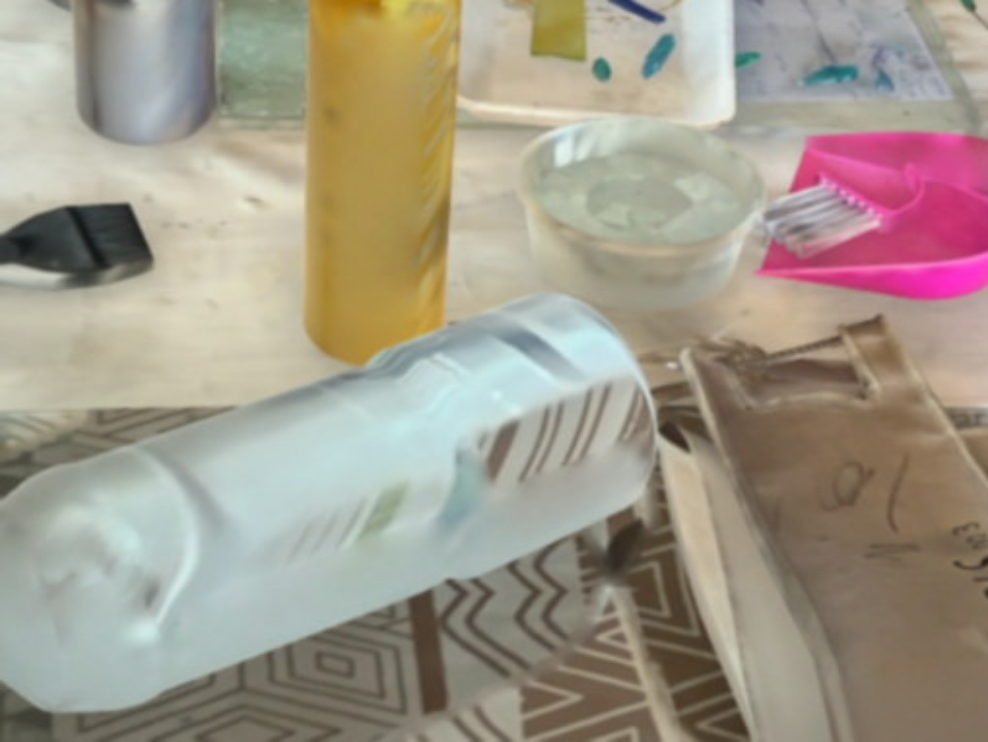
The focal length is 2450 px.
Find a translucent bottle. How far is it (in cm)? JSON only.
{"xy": [222, 509], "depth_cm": 85.0}
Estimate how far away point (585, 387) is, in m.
0.929
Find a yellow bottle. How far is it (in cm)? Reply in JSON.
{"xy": [358, 123], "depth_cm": 99.5}
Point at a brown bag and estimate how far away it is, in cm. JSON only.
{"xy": [901, 564], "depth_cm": 90.6}
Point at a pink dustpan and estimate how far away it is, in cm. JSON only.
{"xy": [934, 267], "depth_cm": 112.9}
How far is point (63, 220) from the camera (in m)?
1.122
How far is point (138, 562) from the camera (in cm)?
82.9
